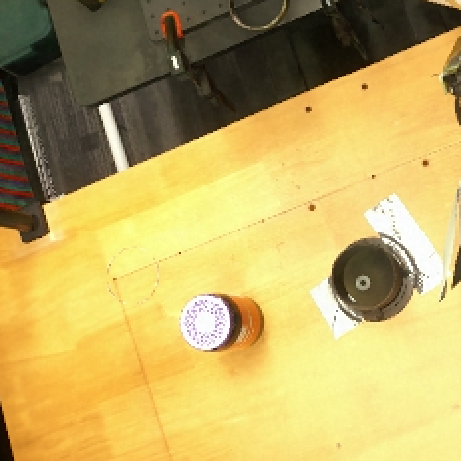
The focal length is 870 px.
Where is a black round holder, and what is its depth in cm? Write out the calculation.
Pixel: (400, 263)
Opposite edges: (318, 307), (422, 234)
Size in the image = √((422 - 318)² + (307 - 234)²) = 127 px
Actual size ≈ 16.4 cm
Depth = focal length · actual size / size in the image = 870 · 16.4 / 127 = 112.3 cm
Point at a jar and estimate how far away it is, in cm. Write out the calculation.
Pixel: (247, 334)
Opposite edges: (237, 349), (239, 294)
Size in the image = √((239 - 237)² + (349 - 294)²) = 55 px
Actual size ≈ 6.8 cm
Depth = focal length · actual size / size in the image = 870 · 6.8 / 55 = 107.6 cm
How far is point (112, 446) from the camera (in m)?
1.18
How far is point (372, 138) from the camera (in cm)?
113.5
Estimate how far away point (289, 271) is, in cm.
114.0
